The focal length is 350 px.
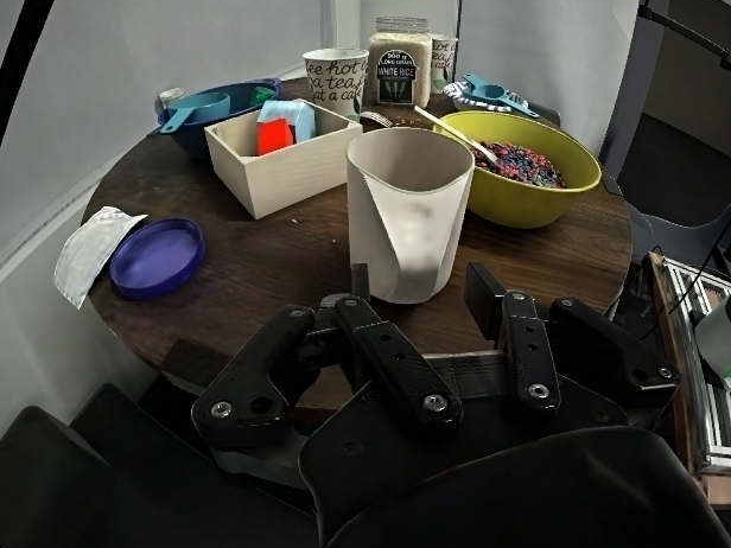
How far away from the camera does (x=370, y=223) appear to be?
208mm

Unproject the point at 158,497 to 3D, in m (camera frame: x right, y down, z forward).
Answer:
(-0.510, 0.552, 0.646)

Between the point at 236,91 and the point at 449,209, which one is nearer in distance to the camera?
the point at 449,209

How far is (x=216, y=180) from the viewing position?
386 millimetres

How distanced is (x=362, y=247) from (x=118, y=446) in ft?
3.187

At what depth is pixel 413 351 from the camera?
0.287 feet

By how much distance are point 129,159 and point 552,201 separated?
576 millimetres

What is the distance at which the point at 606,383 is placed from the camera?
4.02 inches

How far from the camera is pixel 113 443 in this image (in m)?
0.728

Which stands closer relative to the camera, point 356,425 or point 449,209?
point 356,425

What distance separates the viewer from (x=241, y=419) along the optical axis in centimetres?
7.1

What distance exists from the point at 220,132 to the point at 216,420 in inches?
15.10

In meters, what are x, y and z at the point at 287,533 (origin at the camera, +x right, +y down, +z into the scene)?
(-0.171, 0.576, 0.627)

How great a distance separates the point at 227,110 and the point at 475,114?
1.075 feet

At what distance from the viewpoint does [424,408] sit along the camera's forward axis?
0.070 m

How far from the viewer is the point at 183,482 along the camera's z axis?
68.7 cm

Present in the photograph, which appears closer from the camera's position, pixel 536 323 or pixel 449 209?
pixel 536 323
